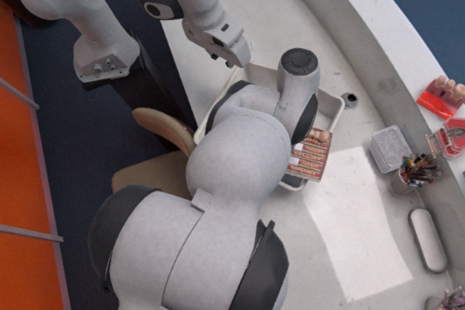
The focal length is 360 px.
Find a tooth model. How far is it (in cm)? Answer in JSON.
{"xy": [441, 91], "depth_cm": 81.2}
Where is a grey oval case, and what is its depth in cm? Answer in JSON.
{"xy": [423, 233], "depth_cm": 93.8}
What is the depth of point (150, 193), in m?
0.380
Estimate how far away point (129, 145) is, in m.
1.935
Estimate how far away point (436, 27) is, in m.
2.041
